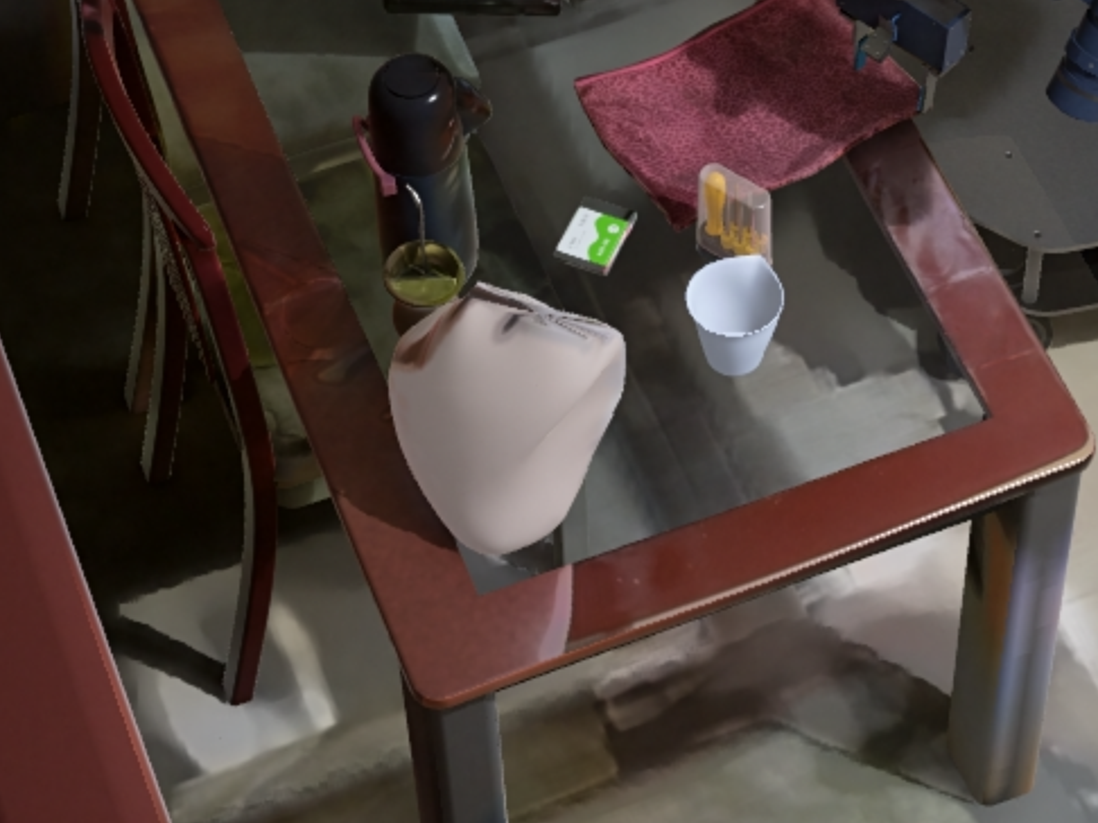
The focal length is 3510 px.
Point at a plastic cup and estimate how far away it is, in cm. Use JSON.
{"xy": [748, 310], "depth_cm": 409.4}
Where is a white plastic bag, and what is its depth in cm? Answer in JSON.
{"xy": [507, 435], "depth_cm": 382.7}
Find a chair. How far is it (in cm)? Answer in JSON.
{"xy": [236, 344], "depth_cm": 413.5}
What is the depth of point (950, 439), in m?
4.020
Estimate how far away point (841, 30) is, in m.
4.389
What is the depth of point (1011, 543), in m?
4.111
